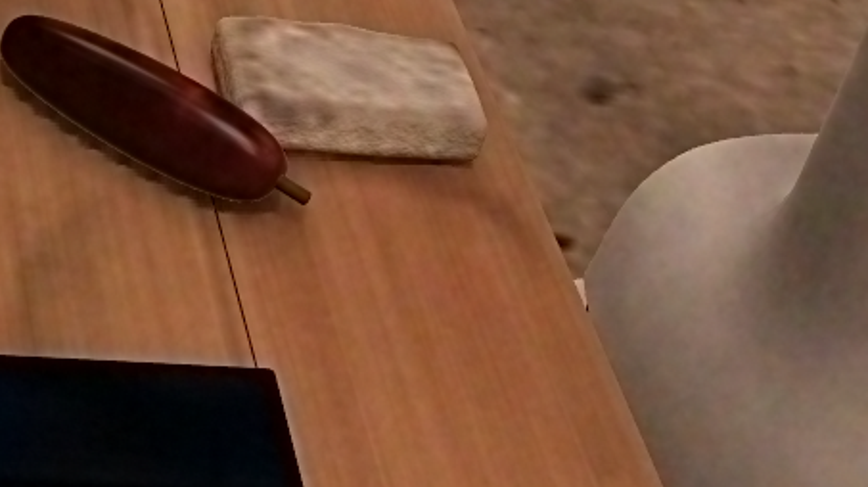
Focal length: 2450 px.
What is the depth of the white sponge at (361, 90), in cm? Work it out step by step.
True size ≈ 10.9 cm
Edges: (218, 78), (478, 100)
Apparent size = √((478 - 218)² + (100 - 78)²) = 261 px
Distance from the camera = focal length × true size / apparent size = 2450 × 10.9 / 261 = 102.3 cm
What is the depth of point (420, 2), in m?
1.122
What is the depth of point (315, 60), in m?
1.018
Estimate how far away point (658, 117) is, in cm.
195.0
